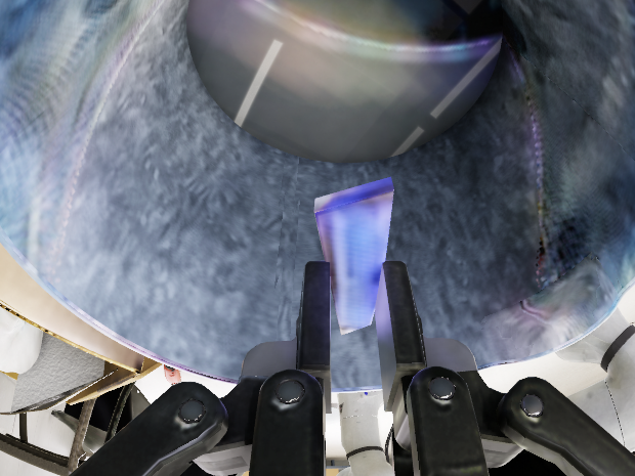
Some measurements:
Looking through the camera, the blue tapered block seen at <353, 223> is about 82 mm away.
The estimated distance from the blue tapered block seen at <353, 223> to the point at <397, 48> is 181 mm.
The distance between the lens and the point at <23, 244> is 87 mm.
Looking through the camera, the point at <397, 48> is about 201 mm away.
